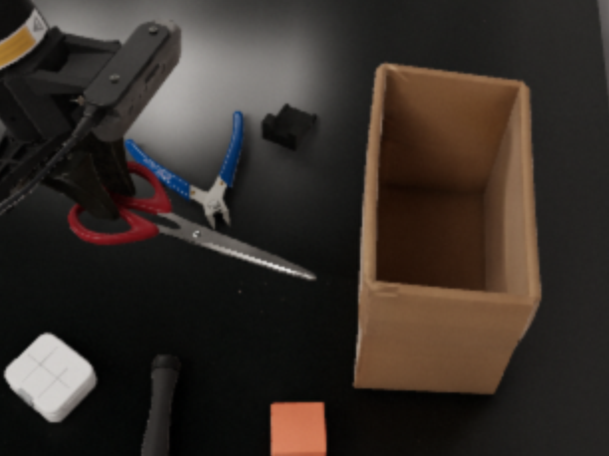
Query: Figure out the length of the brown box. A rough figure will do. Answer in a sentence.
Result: It's about 23 centimetres long.
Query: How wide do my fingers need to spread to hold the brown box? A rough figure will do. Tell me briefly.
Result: Roughly 11 centimetres.
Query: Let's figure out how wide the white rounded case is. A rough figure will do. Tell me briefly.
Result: Somewhere near 5 centimetres.
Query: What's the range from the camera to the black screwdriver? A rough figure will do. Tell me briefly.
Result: Close to 55 centimetres.
